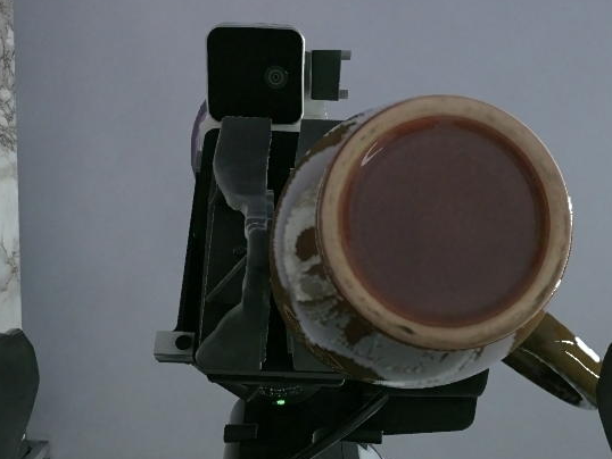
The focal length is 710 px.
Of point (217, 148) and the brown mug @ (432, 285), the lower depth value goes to the brown mug @ (432, 285).
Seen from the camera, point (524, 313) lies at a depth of 4 inches.
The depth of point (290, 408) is 14 inches.
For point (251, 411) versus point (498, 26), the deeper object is point (498, 26).
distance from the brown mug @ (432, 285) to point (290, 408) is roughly 10 inches
